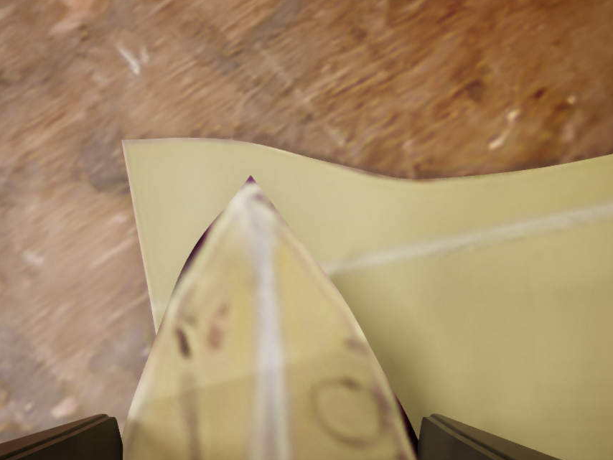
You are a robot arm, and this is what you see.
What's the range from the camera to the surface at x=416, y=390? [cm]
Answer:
14.9cm
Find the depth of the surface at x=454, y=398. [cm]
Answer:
14.8cm
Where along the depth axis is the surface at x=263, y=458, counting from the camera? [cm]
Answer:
10.0cm
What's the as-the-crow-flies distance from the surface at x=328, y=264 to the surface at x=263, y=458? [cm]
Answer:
6.3cm
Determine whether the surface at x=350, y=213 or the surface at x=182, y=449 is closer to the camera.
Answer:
the surface at x=182, y=449
